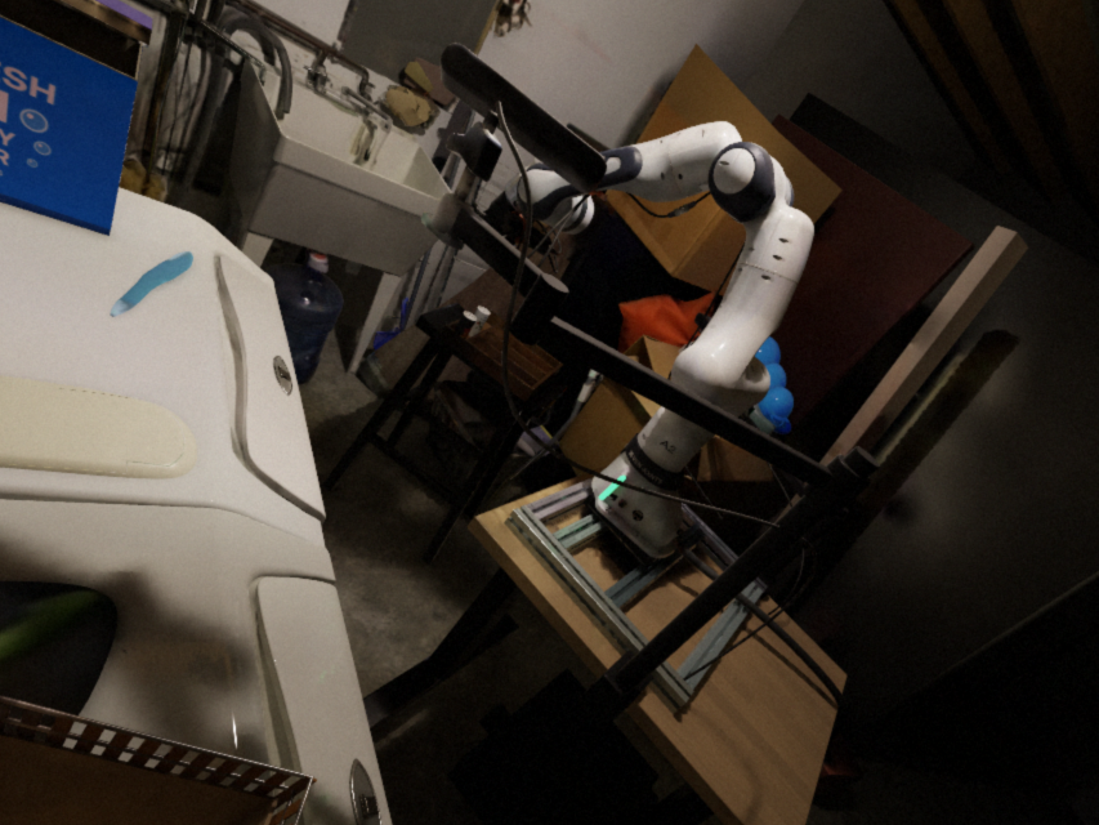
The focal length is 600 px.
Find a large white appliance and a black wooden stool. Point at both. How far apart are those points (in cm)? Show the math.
Large white appliance: pixel (276, 435), depth: about 86.2 cm
Black wooden stool: pixel (437, 346), depth: about 177.9 cm
Difference in the image plane: about 31.4 cm
Depth difference = 177.9 - 86.2 = 91.7 cm
Straight-line distance = sqrt(difference in the image plane^2 + depth difference^2) = sqrt(31.4^2 + 91.7^2) = 96.9 cm
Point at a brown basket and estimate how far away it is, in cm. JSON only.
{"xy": [30, 812], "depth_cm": 40.7}
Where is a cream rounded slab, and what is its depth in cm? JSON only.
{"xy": [101, 437], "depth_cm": 64.8}
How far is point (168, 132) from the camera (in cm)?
197.8
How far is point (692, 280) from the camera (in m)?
2.132
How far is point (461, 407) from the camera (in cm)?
234.5
